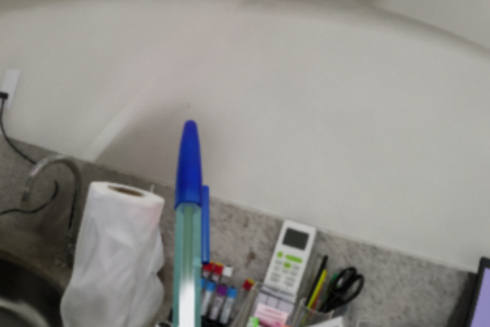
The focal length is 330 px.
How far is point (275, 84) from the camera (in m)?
0.536
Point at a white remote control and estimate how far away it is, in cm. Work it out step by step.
Position in the image: (280, 266)
Edge pixels: (278, 294), (301, 223)
Size in pixels = √((301 - 278)² + (294 - 223)²) = 75 px
Actual size ≈ 11.3 cm
Depth = focal length · actual size / size in pixels = 330 · 11.3 / 75 = 49.7 cm
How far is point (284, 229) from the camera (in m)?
0.491
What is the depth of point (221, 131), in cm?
57.0
